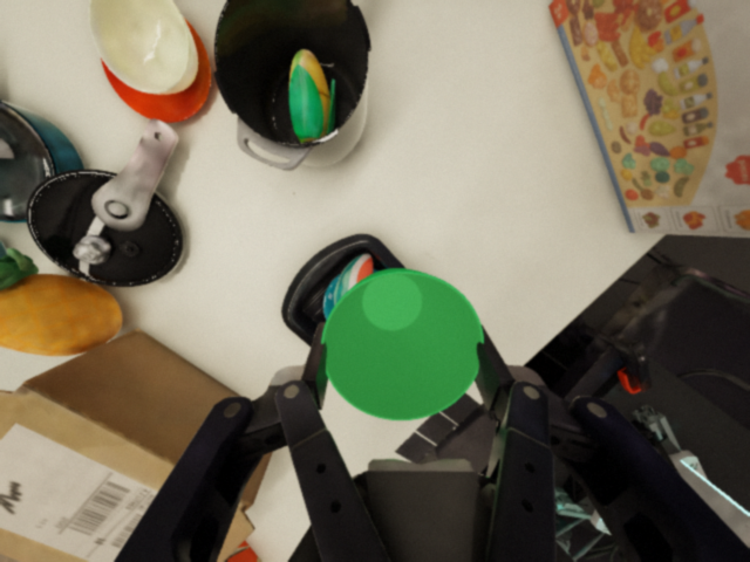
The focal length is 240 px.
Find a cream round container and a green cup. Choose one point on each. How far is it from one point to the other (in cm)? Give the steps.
Cream round container: at (161, 45), depth ≈ 22.9 cm
Green cup: at (377, 331), depth ≈ 18.6 cm
Offset in the image plane ≈ 34.1 cm
Depth offset = 22.9 - 18.6 = 4.3 cm
Total distance = √(offset in the image plane² + depth offset²) = √(34.1² + 4.3²) = 34.4 cm
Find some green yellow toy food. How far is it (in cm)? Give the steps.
Location: (315, 102)
Opposite edges: (289, 96), (334, 96)
Span in pixels = 334 - 289 = 45 px
Actual span ≈ 4.2 cm
Depth = focal length × actual span / span in pixels = 240 × 4.2 / 45 = 22.4 cm
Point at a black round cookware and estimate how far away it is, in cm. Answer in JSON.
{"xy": [103, 233], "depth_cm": 24.1}
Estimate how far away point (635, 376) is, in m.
0.335
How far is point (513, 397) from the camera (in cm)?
8.4
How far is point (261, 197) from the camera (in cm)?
27.4
